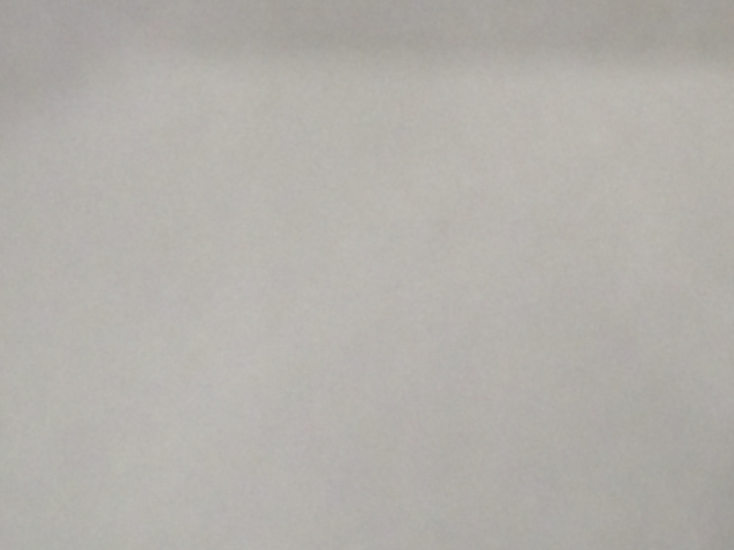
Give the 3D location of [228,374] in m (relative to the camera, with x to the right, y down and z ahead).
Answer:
(-0.019, 0.013, 0.198)

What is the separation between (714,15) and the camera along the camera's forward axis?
0.195 metres

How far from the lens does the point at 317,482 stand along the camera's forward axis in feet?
0.646

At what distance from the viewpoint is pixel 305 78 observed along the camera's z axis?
19.7 cm

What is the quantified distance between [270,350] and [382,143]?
3.2 cm

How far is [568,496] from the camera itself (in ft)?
0.641

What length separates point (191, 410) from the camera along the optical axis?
198 mm

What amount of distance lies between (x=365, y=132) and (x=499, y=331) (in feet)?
0.106

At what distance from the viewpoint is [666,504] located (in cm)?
19.5

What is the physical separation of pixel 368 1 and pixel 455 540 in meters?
0.073

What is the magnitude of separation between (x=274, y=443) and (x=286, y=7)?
5.9 cm

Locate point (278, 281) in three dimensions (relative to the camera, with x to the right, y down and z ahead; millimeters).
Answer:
(-12, 1, 197)

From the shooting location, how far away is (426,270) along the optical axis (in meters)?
0.196

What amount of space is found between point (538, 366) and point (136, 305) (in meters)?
0.055

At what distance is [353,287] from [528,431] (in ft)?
0.099

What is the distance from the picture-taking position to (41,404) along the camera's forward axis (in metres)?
0.199

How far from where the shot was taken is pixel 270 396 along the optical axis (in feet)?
0.648

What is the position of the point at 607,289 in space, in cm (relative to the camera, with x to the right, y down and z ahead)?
(3.2, 0.2, 19.5)
